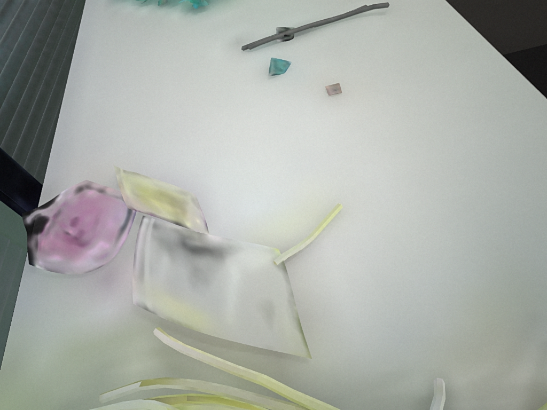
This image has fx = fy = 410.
(1) Give the depth of the teal scrap seen at (280, 66) relative to the camera. Report lengths in metres. Tell me briefly.
Solution: Roughly 0.449 m from the viewpoint.
(2) Answer this for the image: the surface at (527, 22) closer to the camera than the surface at (251, 408)? True or false?
Solution: False
(3) How far away from the viewer does the surface at (189, 386) sit? Report lengths in metres. Tell me briefly.
Solution: About 0.228 m.
